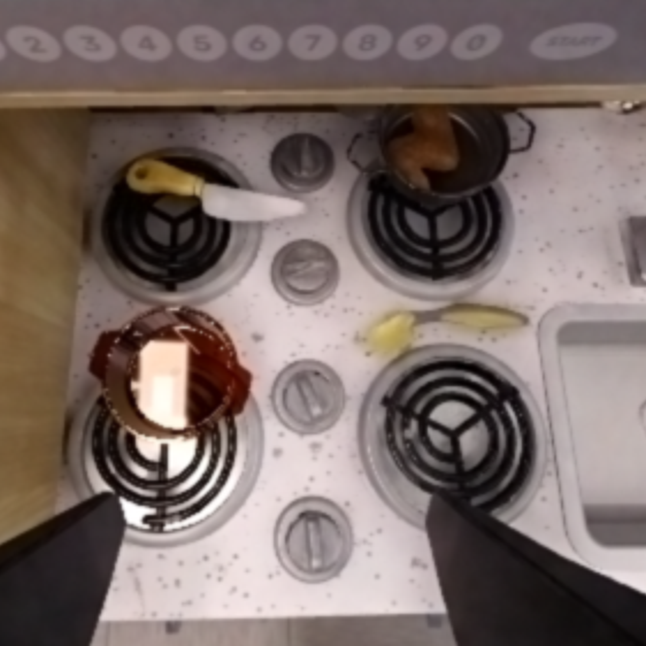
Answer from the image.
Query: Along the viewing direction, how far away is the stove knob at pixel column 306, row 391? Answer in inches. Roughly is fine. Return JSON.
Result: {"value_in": 14}
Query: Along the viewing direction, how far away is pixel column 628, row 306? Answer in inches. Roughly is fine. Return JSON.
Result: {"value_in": 16}
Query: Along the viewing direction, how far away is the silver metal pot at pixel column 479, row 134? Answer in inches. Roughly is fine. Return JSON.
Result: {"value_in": 16}
